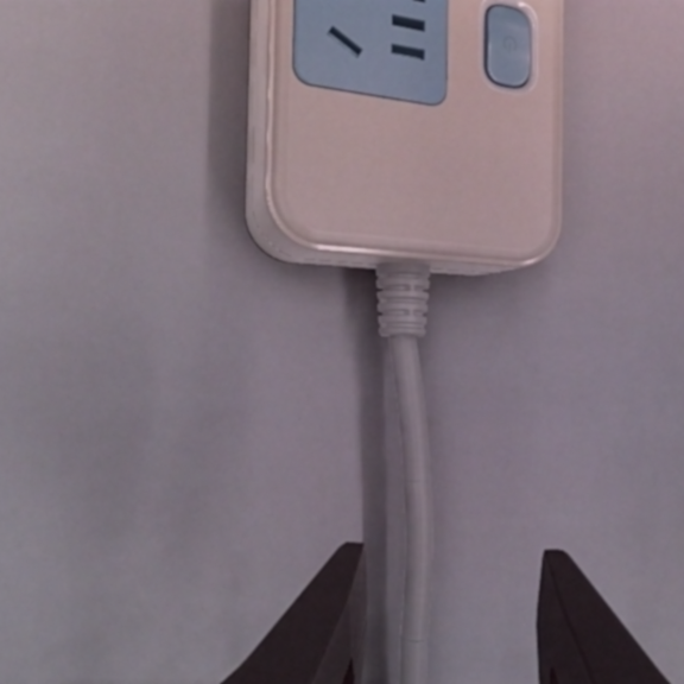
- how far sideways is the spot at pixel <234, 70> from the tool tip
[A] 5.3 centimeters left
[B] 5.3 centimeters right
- A
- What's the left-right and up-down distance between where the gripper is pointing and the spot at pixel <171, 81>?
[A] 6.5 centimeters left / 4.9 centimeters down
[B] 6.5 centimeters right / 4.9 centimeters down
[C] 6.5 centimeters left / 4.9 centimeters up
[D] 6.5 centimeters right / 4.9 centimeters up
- C
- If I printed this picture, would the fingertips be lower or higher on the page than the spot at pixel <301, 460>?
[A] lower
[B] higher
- A
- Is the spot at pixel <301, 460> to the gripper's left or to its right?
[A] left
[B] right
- A
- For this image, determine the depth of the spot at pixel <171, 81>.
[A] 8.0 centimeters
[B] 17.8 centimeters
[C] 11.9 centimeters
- B
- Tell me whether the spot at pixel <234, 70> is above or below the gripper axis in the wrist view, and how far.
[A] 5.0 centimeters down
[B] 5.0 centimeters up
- B
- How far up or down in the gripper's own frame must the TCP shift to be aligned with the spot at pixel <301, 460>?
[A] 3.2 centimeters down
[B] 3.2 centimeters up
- A
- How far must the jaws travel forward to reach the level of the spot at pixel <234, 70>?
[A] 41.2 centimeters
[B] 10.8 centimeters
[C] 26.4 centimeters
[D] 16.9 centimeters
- B
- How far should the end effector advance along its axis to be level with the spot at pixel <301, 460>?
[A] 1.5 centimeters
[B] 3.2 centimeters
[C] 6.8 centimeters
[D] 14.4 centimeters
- C
